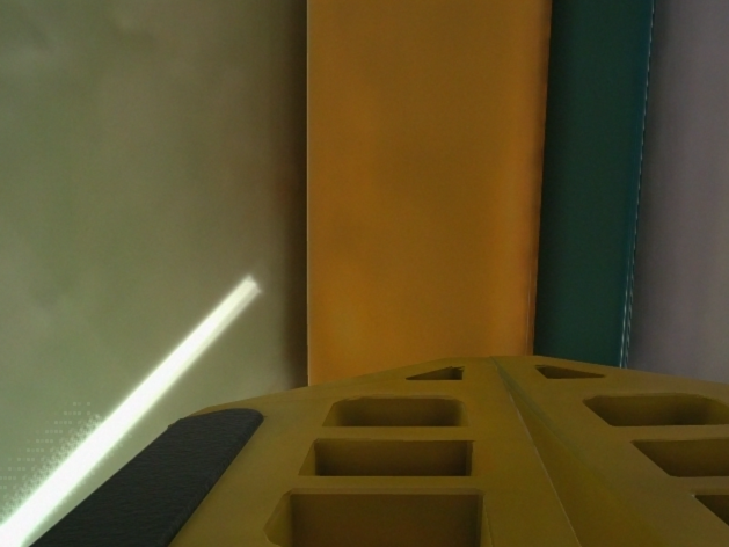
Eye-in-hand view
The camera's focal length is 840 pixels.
In three-dimensional space, how far apart are the dark teal box at [595, 212] and pixel [465, 114]?
Answer: ~2.9 centimetres.
Compared with pixel [355, 248], is pixel [49, 126] farther from the camera?
Answer: No.
Can you tell me which is farther away, the dark teal box at [595, 212] or pixel [157, 366]?
Answer: Pixel [157, 366].
Let me know the depth of pixel [687, 435].
Answer: ~5.7 centimetres.
Tell me which of pixel [589, 133] and pixel [209, 326] is more distant from the lens.
Answer: Pixel [209, 326].
How far is pixel [209, 326] to pixel [589, 133]?
Answer: ~8.7 centimetres.
Compute the norm of the vector from pixel [355, 248] to pixel [687, 435].
Answer: ~11.3 centimetres.
